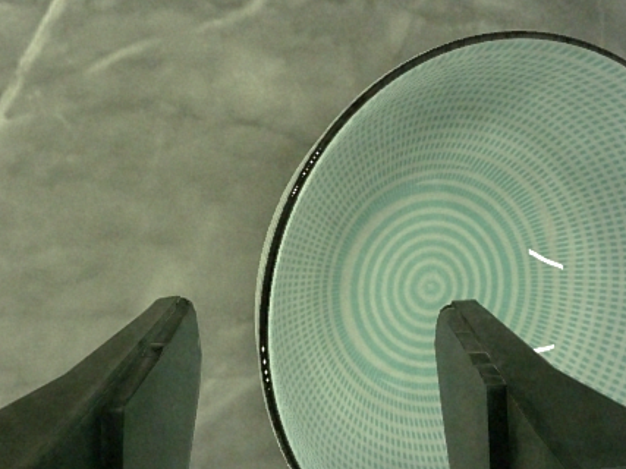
The camera sees the point at (181, 251) at a depth of 223 millimetres.
From the lens, the point at (107, 430) is about 103 millimetres away.
Measured in 3D, the distance from the point at (220, 271) to the point at (540, 295) is 81 millimetres.
Measured from the camera, the point at (494, 188) is 231 millimetres away.
From the lens, the point at (214, 156) is about 224 millimetres away.
The estimated distance from the point at (494, 188) to the point at (587, 249) is 28 millimetres.
The point at (540, 295) appears at a camera distance of 237 millimetres.
